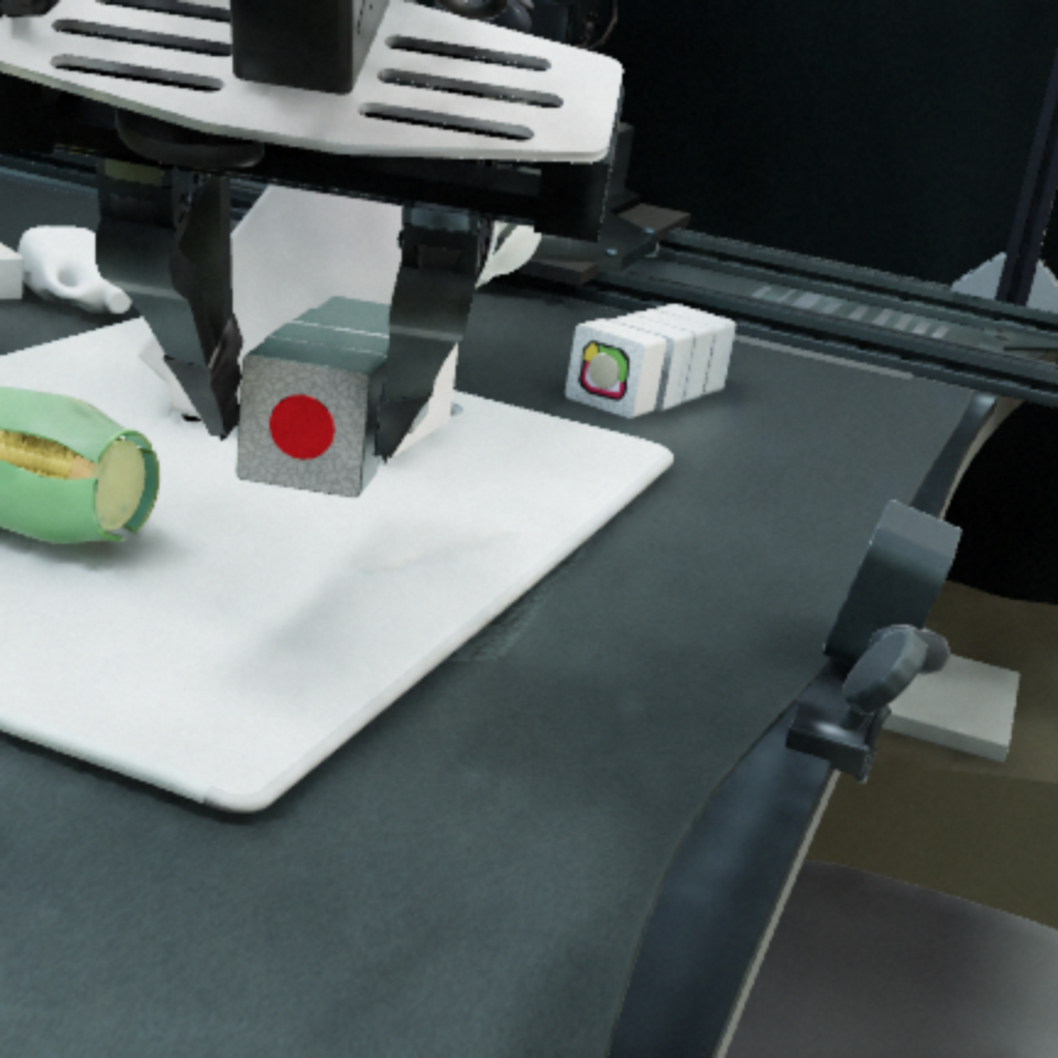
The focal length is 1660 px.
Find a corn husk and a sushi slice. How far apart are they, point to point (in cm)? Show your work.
Corn husk: at (47, 517), depth ≈ 49.7 cm
Sushi slice: at (334, 427), depth ≈ 46.1 cm
Gap across the image ≈ 9.3 cm
Depth gap = 49.7 - 46.1 = 3.6 cm
Total distance = √(gap across the image² + depth gap²) = √(9.3² + 3.6²) = 10.0 cm
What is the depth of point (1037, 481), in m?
1.135
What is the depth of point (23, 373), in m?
0.672
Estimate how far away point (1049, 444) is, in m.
1.124
